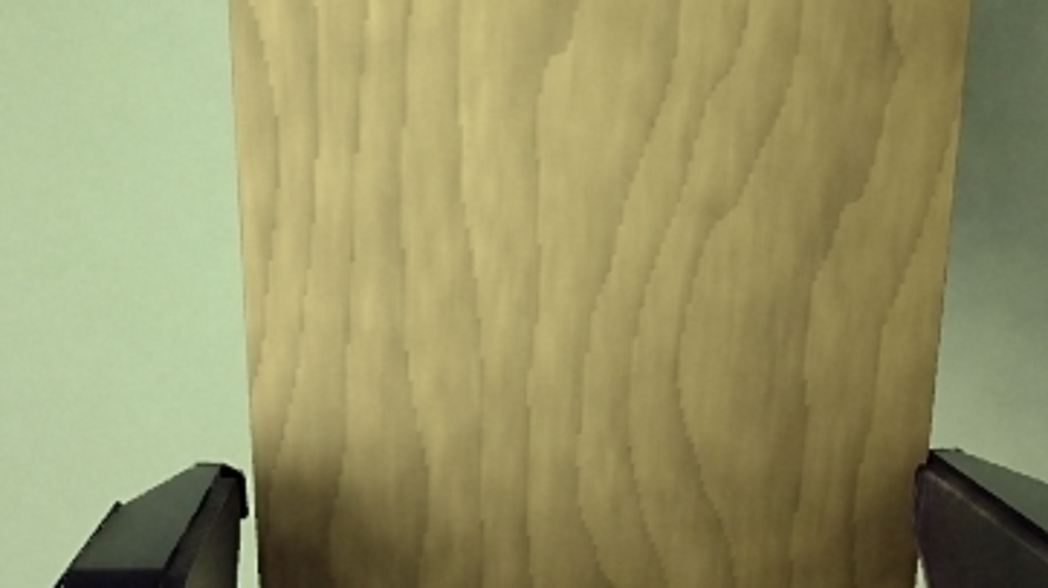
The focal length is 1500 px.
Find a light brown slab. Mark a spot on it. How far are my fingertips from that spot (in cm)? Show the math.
Where the fingertips would meet: at (593, 470), depth ~ 12.3 cm
Light brown slab: at (496, 378), depth ~ 11.3 cm
Ahead = object depth - fingertip depth = 11.3 - 12.3 = -1.0 cm
Right of the fingertips ~ -0.9 cm
Down from the fingertips ~ -0.8 cm
Distance = sqrt(ahead**2 + right**2 + down**2) = sqrt((-1.0)**2 + (-0.9)**2 + (-0.8)**2) = 1.6 cm
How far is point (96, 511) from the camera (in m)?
0.446
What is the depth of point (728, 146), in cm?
11.0
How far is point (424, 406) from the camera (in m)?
0.113
